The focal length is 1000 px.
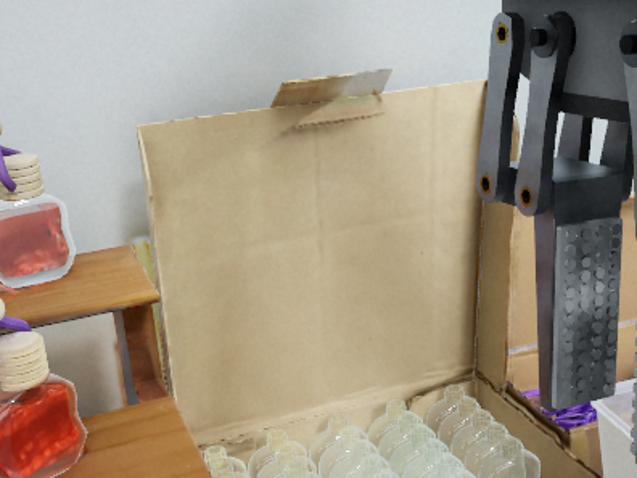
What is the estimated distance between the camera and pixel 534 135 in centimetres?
26.0

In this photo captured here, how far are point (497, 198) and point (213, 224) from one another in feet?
0.95

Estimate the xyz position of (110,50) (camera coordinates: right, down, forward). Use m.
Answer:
(-0.109, -0.099, 0.539)

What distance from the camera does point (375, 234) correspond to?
1.937 feet

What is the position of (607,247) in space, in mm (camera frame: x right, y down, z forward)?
(81, 2, 272)

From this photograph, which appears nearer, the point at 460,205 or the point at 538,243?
the point at 538,243

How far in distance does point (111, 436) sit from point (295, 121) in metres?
0.20

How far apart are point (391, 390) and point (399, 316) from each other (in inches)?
2.21

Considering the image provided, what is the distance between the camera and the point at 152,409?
0.44 metres

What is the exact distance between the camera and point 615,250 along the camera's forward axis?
0.27 m

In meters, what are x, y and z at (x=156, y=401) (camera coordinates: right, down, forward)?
(-0.070, 0.071, 0.444)

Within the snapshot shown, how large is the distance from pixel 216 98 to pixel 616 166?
0.33 m

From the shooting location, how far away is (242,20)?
1.822 ft

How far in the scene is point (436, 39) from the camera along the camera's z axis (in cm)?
59.5

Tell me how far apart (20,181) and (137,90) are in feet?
0.42

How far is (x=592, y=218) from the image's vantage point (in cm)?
27.0

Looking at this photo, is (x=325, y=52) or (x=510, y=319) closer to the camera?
(x=325, y=52)

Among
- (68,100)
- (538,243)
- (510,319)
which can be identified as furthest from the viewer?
(510,319)

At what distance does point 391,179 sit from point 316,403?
0.15m

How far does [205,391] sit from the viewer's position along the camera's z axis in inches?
23.61

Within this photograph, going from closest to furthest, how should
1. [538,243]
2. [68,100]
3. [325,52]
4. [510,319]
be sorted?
[538,243] < [68,100] < [325,52] < [510,319]

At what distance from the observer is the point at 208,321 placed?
1.899 feet
